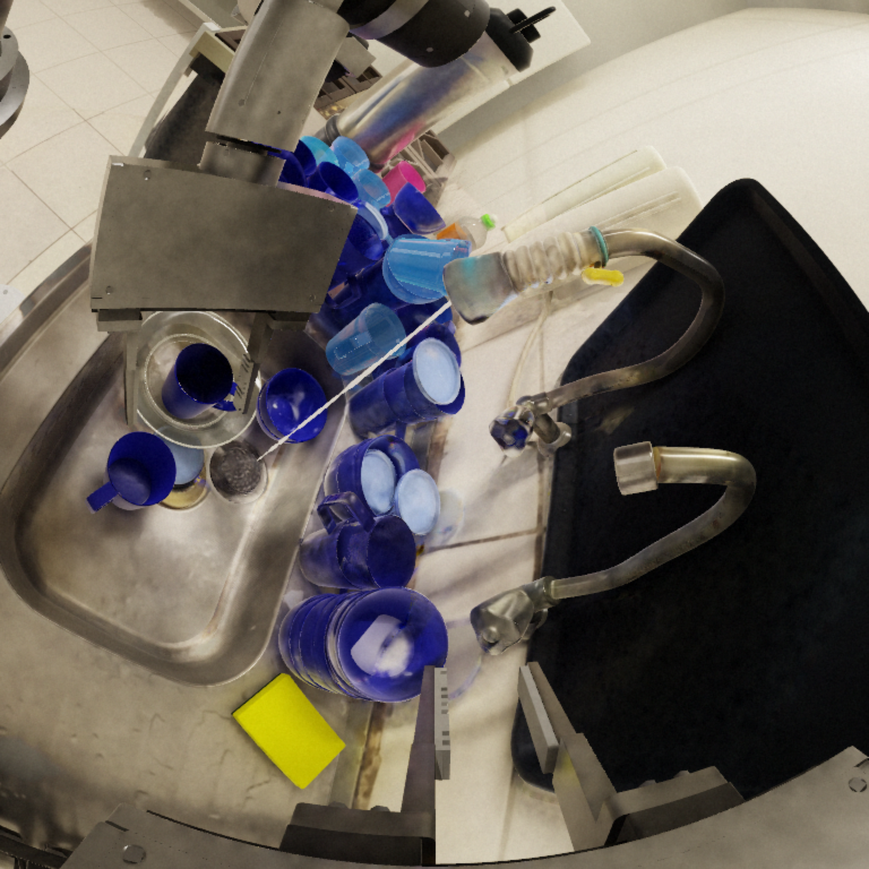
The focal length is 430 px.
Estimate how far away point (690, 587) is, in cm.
23.7
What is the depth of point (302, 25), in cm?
13.1
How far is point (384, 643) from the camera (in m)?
0.389
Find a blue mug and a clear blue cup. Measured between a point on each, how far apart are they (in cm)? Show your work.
Blue mug: at (389, 564), depth: about 46.8 cm
Clear blue cup: at (376, 319), depth: about 60.3 cm
Offset across the image: about 31.3 cm
Depth offset = 60.3 - 46.8 = 13.5 cm
Total distance = sqrt(offset across the image^2 + depth offset^2) = sqrt(31.3^2 + 13.5^2) = 34.1 cm
